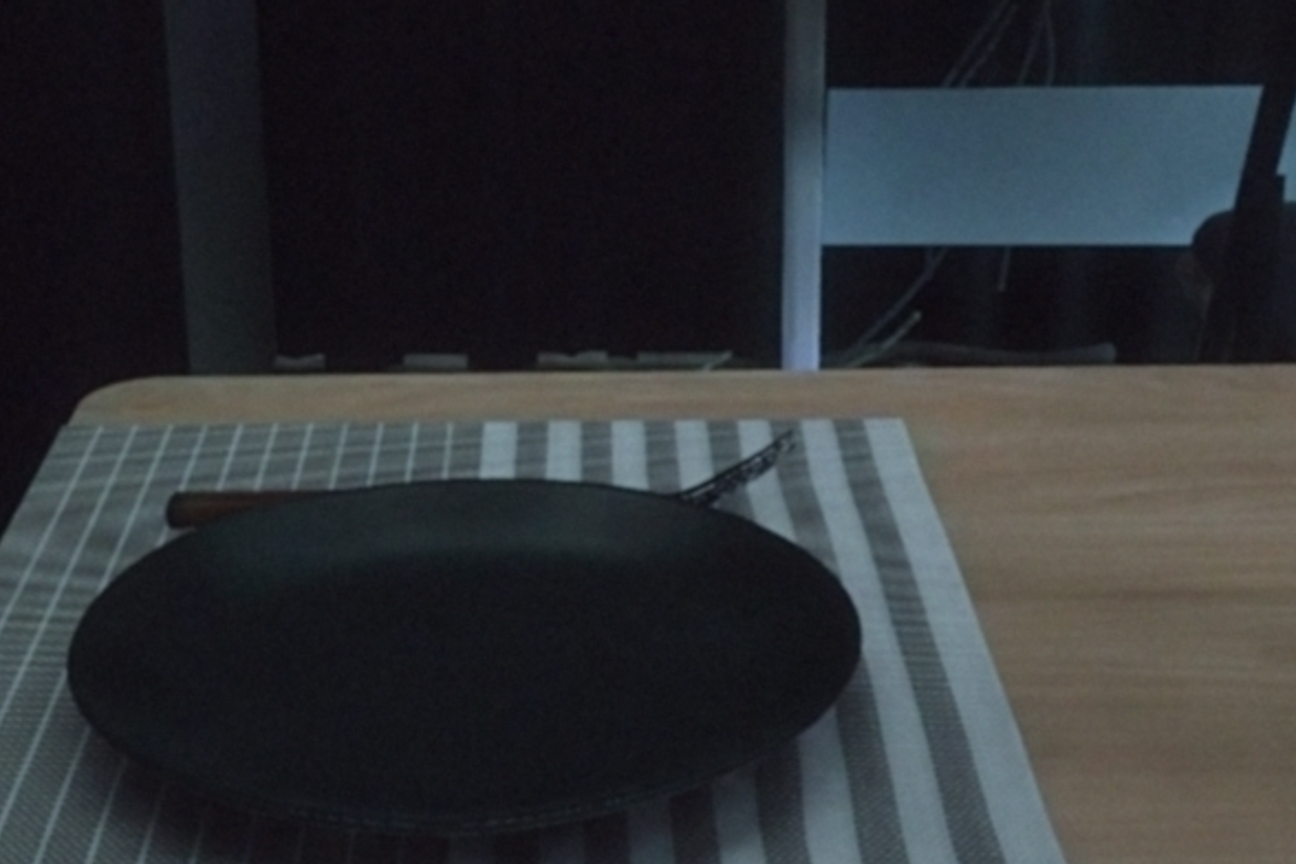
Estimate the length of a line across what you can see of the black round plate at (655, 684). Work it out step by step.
True span ≈ 20.9 cm
Edge pixels: (66, 656), (859, 656)
Span in the image = 859 - 66 = 793 px
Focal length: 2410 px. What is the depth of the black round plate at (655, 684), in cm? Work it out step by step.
Depth = focal length * true span / span in the image = 2410 * 20.9 / 793 = 63.5 cm
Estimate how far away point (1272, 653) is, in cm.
69.4
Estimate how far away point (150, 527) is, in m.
0.78
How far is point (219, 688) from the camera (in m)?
0.65
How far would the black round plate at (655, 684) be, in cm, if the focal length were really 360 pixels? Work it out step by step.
Depth = focal length * true span / span in the image = 360 * 20.9 / 793 = 9.5 cm
